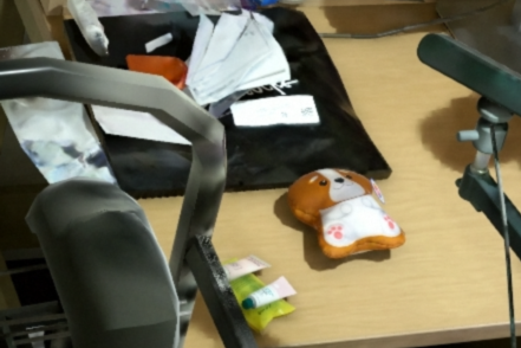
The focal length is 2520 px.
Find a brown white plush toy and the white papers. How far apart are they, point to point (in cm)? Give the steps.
Brown white plush toy: at (350, 231), depth ≈ 277.1 cm
White papers: at (215, 57), depth ≈ 289.8 cm
Difference across the image ≈ 24.7 cm
Depth difference = 289.8 − 277.1 = 12.7 cm
Distance = √(difference across the image² + depth difference²) = √(24.7² + 12.7²) = 27.8 cm
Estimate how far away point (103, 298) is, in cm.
147.5
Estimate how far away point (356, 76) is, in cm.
307.4
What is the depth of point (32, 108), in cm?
285.3
